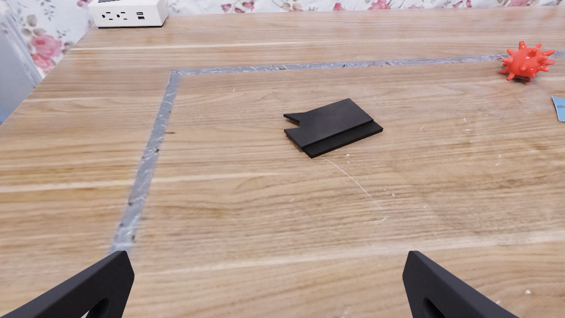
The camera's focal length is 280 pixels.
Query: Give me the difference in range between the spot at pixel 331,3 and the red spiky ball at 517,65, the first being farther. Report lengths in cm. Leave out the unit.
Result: 23.3
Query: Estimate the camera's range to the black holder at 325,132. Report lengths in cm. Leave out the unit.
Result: 37.1
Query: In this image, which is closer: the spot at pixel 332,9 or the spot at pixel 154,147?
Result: spot at pixel 154,147
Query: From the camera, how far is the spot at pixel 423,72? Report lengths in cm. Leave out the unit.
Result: 50.5
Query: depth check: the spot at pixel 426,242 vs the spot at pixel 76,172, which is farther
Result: spot at pixel 76,172
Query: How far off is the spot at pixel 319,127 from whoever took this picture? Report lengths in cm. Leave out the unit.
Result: 37.7
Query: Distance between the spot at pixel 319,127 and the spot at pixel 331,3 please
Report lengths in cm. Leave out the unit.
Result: 47.8
